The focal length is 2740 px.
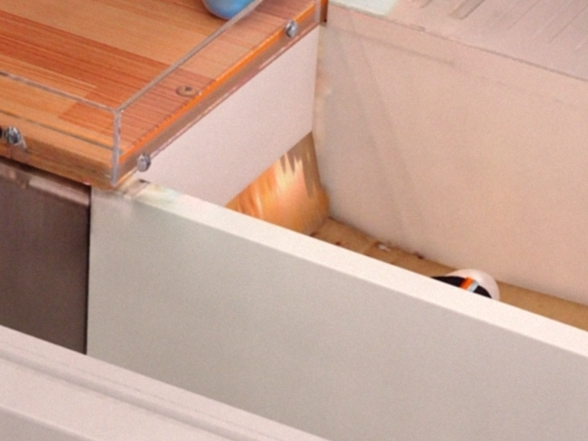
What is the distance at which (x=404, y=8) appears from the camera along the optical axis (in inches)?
44.15

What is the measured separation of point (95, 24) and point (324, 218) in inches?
5.65

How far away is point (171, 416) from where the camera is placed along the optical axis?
2.889 ft

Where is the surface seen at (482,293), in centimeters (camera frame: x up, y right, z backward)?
(-2.8, 7.3, -106.9)

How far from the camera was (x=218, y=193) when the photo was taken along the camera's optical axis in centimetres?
109.3

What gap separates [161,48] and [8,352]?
213mm

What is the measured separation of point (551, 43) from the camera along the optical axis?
43.43 inches

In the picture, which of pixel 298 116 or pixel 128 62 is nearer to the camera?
pixel 128 62

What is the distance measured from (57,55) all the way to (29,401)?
0.741 feet

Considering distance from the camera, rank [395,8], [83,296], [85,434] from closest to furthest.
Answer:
1. [85,434]
2. [83,296]
3. [395,8]

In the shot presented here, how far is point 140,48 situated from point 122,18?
26mm

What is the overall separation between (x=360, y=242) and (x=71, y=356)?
28.4 cm

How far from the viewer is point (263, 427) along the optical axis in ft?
2.871

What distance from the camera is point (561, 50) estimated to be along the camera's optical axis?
3.604 feet

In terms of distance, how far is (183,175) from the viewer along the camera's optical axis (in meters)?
1.059

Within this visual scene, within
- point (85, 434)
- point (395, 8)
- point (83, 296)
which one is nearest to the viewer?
point (85, 434)

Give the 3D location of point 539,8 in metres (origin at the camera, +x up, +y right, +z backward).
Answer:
(0.087, 0.101, -1.128)

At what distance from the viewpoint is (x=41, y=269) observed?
3.435 feet

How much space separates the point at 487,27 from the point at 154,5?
13.5 centimetres

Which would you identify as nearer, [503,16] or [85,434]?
[85,434]

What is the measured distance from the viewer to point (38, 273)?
1.049 meters

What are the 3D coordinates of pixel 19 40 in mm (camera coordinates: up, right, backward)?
(71, -108, -1078)

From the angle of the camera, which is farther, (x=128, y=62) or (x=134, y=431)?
(x=128, y=62)
